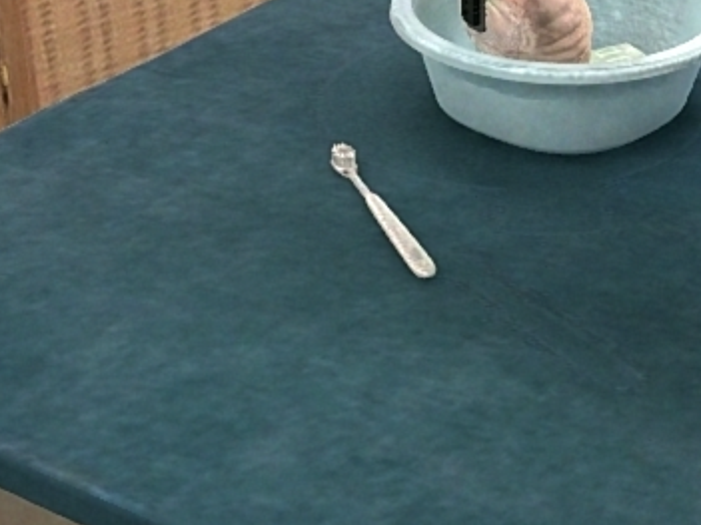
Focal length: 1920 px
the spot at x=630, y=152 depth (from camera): 1.41 m.
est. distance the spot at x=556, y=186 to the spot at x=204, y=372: 0.33 m.
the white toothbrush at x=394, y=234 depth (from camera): 1.30 m.
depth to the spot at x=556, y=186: 1.37 m.
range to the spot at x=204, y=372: 1.17 m.
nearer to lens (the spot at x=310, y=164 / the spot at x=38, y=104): The spot at x=310, y=164.
